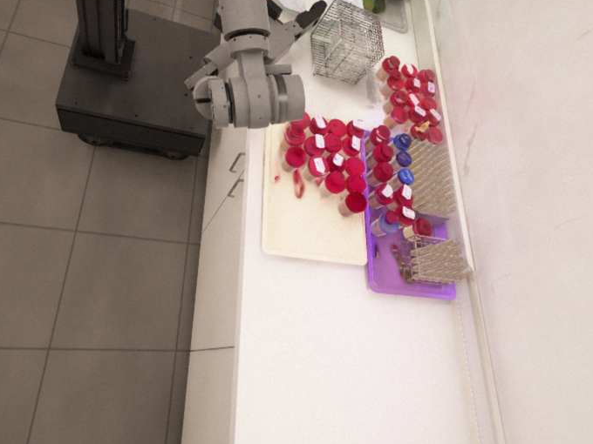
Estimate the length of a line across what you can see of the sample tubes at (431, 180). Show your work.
Physical span ≈ 21.1 cm
Edge pixels: (427, 141), (436, 214)
Apparent span = √((436 − 427)² + (214 − 141)²) = 74 px
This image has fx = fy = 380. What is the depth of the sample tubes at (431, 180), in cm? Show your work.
Distance from the camera = focal length × physical span / apparent span = 380 × 21.1 / 74 = 108.4 cm
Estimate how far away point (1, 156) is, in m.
1.554
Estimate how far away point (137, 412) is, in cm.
142.7
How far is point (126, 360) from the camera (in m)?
1.472
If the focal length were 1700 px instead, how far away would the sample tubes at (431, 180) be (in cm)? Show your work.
Distance from the camera = focal length × physical span / apparent span = 1700 × 21.1 / 74 = 484.7 cm
